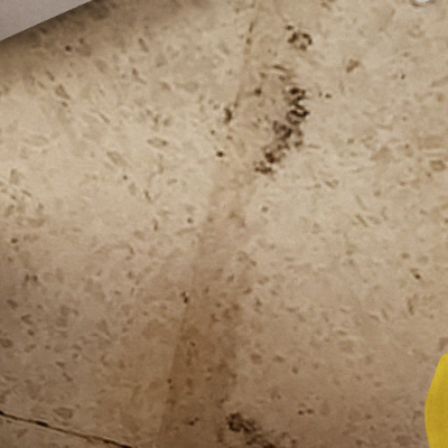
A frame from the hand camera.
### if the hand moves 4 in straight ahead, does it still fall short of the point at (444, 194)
yes

